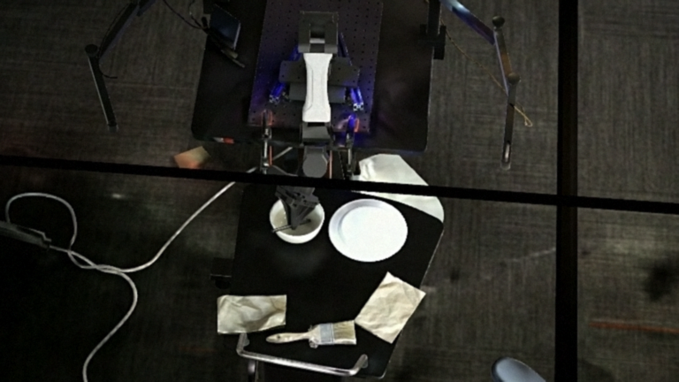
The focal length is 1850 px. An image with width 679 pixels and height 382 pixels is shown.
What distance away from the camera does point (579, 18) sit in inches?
235.45

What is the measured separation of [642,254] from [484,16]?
103.9 centimetres

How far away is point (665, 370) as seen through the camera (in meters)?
5.136

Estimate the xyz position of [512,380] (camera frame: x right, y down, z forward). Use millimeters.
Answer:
(406, 446, 4356)

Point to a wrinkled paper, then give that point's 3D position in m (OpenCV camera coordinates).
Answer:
[384, 322], at (0.105, 0.310, 4.373)

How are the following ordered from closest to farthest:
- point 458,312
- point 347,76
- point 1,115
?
point 347,76, point 458,312, point 1,115

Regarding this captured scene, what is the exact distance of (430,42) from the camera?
4.819 metres

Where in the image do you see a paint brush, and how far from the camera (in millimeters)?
(340, 336), 4335 millimeters

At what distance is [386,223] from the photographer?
4548 mm

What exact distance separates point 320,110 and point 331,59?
9.93 inches

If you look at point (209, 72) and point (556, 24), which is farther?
point (556, 24)

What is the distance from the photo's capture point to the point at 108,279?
5.304 meters

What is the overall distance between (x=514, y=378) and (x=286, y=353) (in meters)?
0.538

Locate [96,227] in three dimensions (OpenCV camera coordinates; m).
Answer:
(-0.709, 0.107, 5.421)

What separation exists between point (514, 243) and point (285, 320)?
1240 mm

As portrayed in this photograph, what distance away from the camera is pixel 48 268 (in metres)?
5.326

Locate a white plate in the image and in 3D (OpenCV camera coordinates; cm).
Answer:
(387, 228), at (11.8, 9.2, 453.7)

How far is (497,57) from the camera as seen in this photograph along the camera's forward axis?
586.6 centimetres

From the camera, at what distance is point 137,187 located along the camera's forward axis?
5518mm

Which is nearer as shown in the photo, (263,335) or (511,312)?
(263,335)
